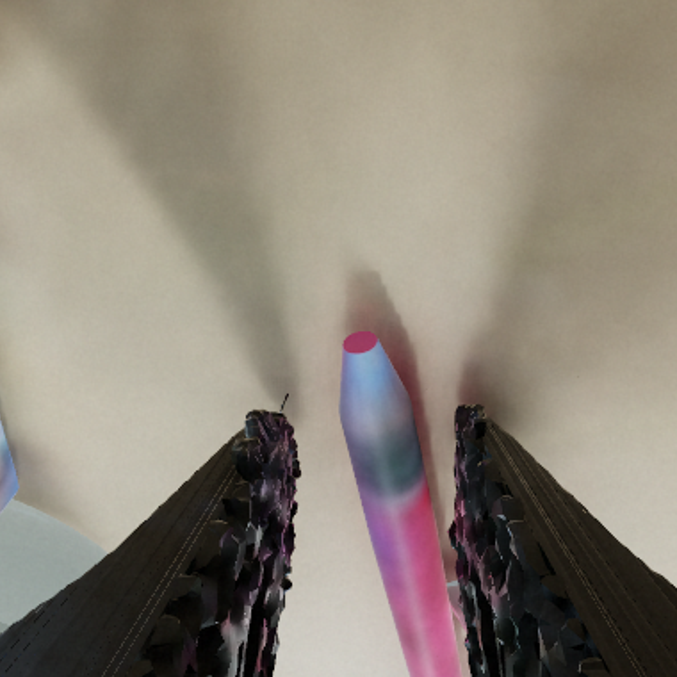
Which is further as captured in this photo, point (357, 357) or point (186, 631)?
point (357, 357)

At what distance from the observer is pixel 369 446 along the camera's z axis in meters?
0.074

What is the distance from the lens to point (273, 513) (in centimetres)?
7.0

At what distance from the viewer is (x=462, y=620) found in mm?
106

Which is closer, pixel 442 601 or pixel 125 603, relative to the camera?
pixel 125 603

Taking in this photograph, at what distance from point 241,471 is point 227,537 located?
0.010m

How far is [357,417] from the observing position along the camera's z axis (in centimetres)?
7.2

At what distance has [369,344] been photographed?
69mm

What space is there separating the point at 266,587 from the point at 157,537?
0.023m

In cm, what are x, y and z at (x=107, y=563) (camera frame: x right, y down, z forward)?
(-1.7, 1.7, 4.7)

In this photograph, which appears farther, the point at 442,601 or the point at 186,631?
the point at 442,601

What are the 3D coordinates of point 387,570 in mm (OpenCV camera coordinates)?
(7, 34, 91)

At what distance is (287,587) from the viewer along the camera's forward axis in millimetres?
79

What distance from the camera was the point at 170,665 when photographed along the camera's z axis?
0.039 m

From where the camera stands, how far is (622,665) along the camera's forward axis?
35mm

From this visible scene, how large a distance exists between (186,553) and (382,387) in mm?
30

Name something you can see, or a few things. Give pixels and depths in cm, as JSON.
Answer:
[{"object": "pink pen", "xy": [407, 587], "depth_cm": 9.2}]
